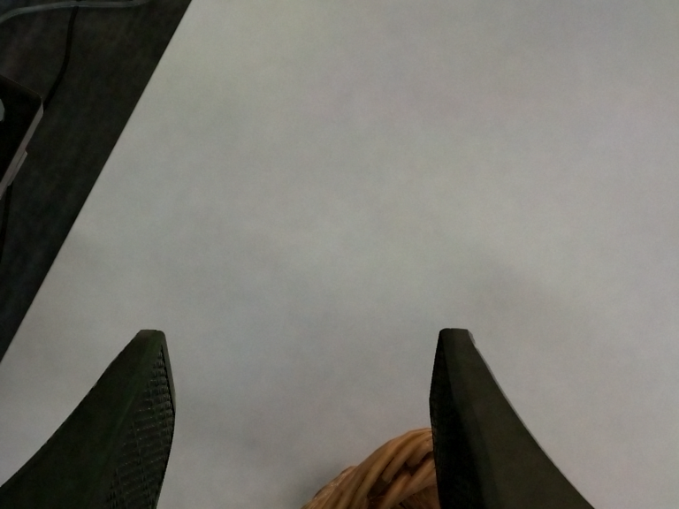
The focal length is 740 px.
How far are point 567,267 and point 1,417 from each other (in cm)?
21.1

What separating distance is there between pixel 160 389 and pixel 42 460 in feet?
0.104

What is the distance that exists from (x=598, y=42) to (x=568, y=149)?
0.045m

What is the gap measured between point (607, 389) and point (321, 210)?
143 millimetres

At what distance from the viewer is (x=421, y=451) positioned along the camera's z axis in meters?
0.199

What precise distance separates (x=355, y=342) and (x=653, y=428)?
0.142 meters

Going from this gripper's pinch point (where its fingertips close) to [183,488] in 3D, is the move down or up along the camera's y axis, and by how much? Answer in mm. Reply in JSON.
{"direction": "down", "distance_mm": 54}

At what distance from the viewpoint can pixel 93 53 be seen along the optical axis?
0.938 m

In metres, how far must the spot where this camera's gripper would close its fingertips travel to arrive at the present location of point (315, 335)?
0.109

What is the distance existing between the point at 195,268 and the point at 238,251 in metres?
0.015

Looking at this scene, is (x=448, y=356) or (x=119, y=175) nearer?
(x=448, y=356)

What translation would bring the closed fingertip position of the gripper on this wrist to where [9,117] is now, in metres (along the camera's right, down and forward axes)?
(-0.063, -0.054, 0.005)

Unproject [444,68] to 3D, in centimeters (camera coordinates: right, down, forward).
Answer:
(3.9, -6.9, 27.4)

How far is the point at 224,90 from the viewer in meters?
0.247

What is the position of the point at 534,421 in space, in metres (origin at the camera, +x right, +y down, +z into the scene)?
(0.077, 0.066, 0.293)

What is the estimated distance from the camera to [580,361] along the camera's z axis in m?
0.299

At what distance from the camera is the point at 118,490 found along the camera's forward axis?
0.391 ft

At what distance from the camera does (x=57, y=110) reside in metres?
0.927

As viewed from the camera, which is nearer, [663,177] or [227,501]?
[227,501]

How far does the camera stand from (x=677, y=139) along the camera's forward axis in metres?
0.312

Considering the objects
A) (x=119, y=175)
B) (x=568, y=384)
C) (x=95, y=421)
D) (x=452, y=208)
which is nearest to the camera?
(x=95, y=421)

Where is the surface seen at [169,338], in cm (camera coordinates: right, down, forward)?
(-5.6, 2.8, 24.4)

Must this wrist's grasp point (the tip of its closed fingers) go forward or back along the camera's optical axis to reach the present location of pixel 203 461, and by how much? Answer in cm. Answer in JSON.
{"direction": "forward", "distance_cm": 9.7}

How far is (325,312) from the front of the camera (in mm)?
262

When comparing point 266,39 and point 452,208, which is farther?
point 452,208

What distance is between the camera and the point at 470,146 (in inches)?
10.98

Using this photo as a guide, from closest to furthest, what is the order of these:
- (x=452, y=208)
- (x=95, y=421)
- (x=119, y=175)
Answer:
1. (x=95, y=421)
2. (x=119, y=175)
3. (x=452, y=208)
